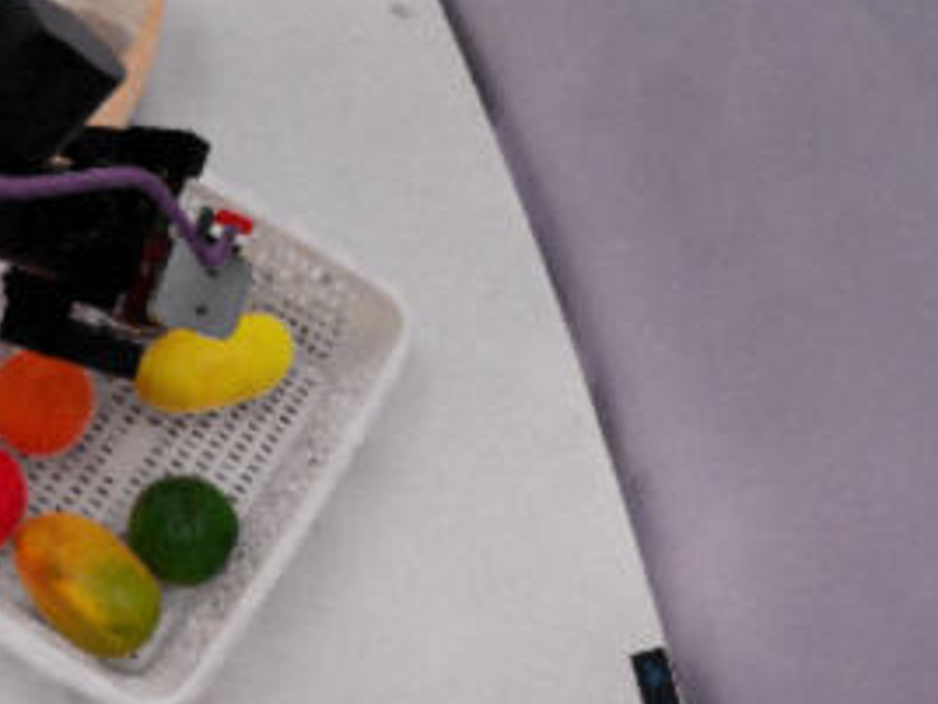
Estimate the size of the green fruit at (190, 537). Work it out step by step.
Actual span ≈ 7.3 cm
Opposite edges: (143, 490), (223, 570)
Span in pixels = sqrt((223 - 143)^2 + (570 - 490)^2) = 113 px
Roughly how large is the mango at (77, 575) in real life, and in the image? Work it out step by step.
Actual span ≈ 10.9 cm
Opposite edges: (25, 522), (146, 644)
Span in pixels = sqrt((146 - 25)^2 + (644 - 522)^2) = 172 px
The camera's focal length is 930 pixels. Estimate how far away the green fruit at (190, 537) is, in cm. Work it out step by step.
Distance = focal length * actual span / span in pixels = 930 * 7.3 / 113 = 60.1 cm
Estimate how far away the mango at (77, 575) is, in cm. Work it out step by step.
Distance = focal length * actual span / span in pixels = 930 * 10.9 / 172 = 58.9 cm
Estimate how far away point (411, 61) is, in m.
0.922
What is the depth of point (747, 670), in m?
0.643
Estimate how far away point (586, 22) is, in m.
0.758
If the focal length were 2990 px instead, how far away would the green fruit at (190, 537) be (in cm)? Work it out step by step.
Distance = focal length * actual span / span in pixels = 2990 * 7.3 / 113 = 193.2 cm
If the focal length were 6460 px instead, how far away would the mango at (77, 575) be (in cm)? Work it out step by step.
Distance = focal length * actual span / span in pixels = 6460 * 10.9 / 172 = 409.4 cm
